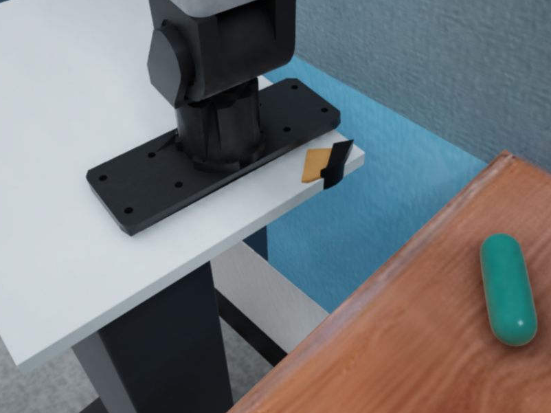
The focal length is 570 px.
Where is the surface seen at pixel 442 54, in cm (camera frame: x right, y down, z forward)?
(12.7, -11.6, 42.4)

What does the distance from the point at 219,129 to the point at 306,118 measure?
9.6cm

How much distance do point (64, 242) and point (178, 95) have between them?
5.24 inches

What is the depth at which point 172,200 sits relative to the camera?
0.40 m

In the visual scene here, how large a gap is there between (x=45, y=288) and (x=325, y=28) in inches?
12.37

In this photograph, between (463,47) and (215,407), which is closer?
(463,47)

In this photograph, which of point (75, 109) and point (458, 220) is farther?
point (75, 109)

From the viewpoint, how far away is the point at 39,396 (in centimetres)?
114.0

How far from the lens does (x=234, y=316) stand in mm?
1174

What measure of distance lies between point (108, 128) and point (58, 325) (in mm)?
184

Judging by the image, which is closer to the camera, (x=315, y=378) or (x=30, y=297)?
(x=315, y=378)

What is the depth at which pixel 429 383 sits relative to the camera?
0.30m

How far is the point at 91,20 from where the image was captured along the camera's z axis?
23.29 inches

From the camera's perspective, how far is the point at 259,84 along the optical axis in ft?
1.69

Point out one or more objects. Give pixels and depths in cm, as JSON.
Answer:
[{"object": "teal capsule-shaped toy", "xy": [513, 323], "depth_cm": 30.0}, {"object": "clamp", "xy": [319, 159], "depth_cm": 44.3}]

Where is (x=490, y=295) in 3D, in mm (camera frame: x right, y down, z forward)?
(122, 50, 319)

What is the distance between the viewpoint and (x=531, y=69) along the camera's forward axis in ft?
1.24

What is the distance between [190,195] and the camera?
1.336 ft
